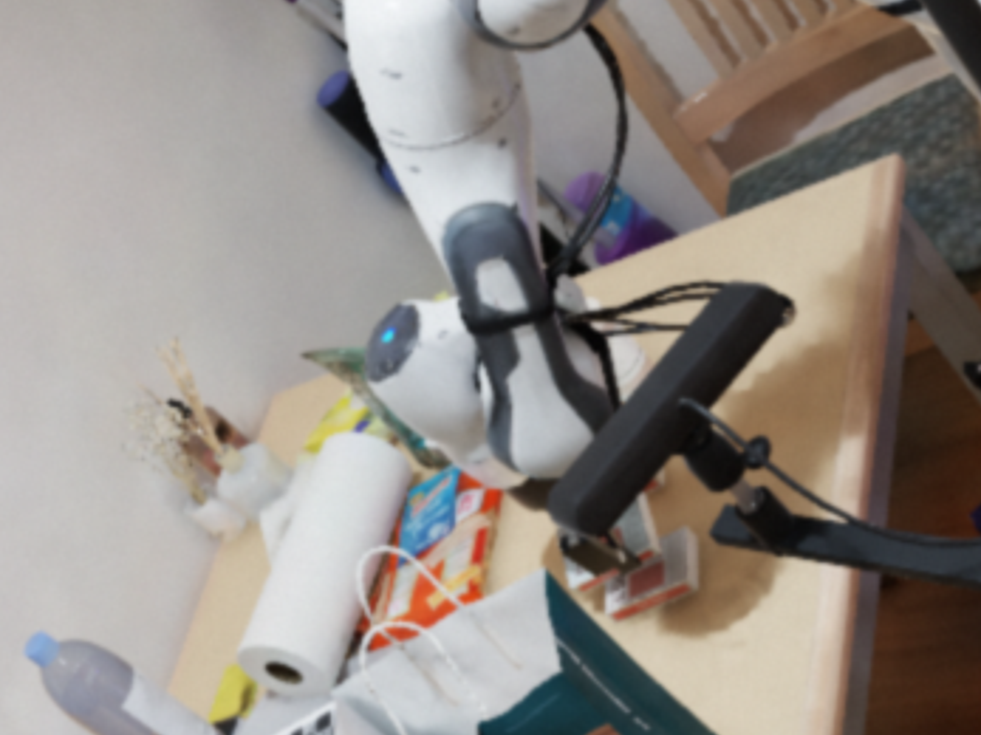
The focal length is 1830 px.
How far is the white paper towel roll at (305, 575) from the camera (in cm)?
199.9
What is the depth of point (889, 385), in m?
1.75
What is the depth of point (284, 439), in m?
2.31
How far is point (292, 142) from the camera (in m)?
2.58
